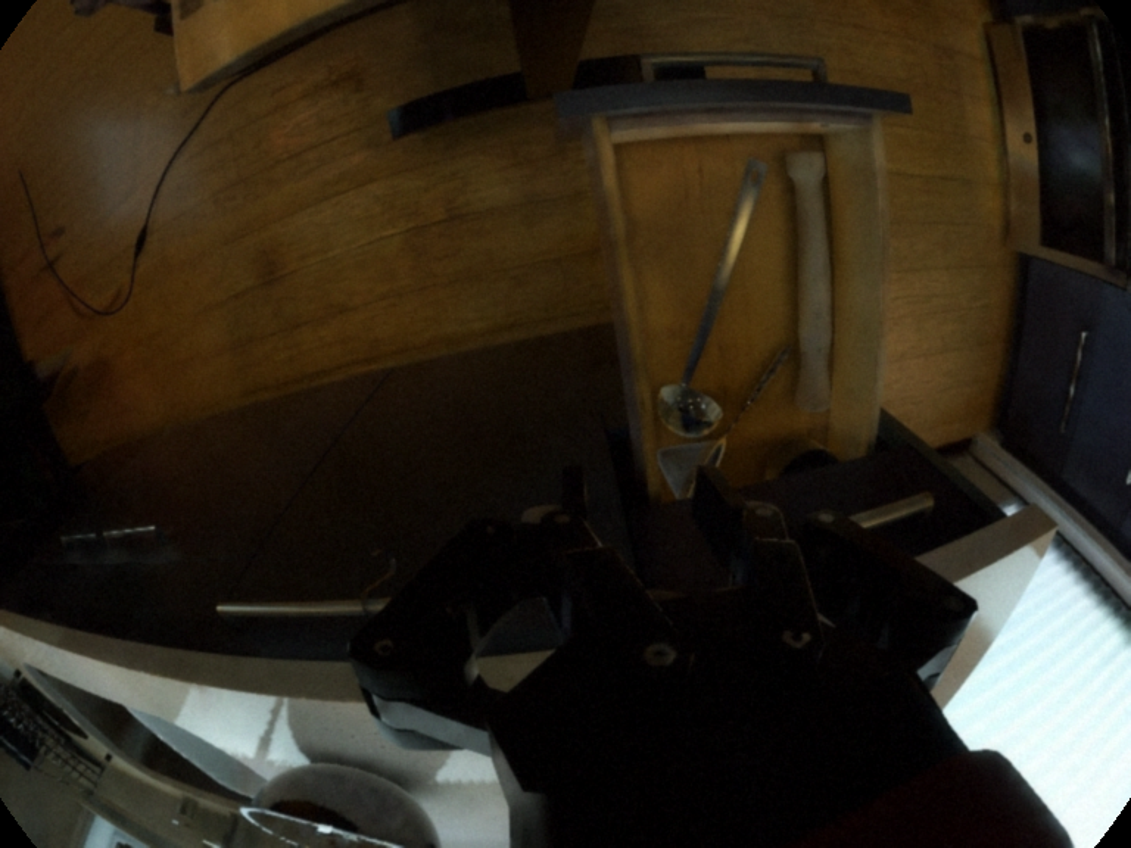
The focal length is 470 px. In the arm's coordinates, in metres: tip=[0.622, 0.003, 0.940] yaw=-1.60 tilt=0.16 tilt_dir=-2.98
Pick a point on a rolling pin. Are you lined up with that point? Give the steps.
Rolling pin: pixel (812, 286)
Spot straight below the gripper: (560, 247)
Offset right in the picture ~ 0.232 m
Offset up in the picture ~ 0.040 m (as if seen from straight overhead; perspective puts the point's pixel below the landing spot)
Picture right, in the arm's axes = (cos(yaw), sin(yaw)) = (cos(-1.60), sin(-1.60)) = (-0.029, -1.000)
Picture up, in the arm's axes = (-sin(yaw), cos(yaw)) = (1.000, -0.029)
Move = offset right * picture right + offset up * picture up = 0.232 * (-0.029, -1.000) + 0.040 * (1.000, -0.029) = (0.033, -0.233) m
New position = tip + move = (0.622, 0.003) + (0.033, -0.233) = (0.655, -0.230) m
Length of the move = sqrt(0.033**2 + (-0.233)**2) = 0.235 m
Lined up (within 0.02 m)? 0.235 >= 0.02, so no
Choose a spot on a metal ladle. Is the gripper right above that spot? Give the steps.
Metal ladle: pixel (673, 399)
Spot straight below the gripper: (560, 247)
Offset right in the picture ~ 0.105 m
Offset up in the picture ~ -0.101 m
Picture right, in the arm's axes = (cos(yaw), sin(yaw)) = (cos(-1.60), sin(-1.60)) = (-0.029, -1.000)
Picture up, in the arm's axes = (-sin(yaw), cos(yaw)) = (1.000, -0.029)
Move = offset right * picture right + offset up * picture up = 0.105 * (-0.029, -1.000) + (-0.101) * (1.000, -0.029) = (-0.104, -0.102) m
New position = tip + move = (0.622, 0.003) + (-0.104, -0.102) = (0.518, -0.099) m
Length of the move = sqrt((-0.104)**2 + (-0.102)**2) = 0.146 m
Lined up (within 0.02 m)? 0.146 >= 0.02, so no
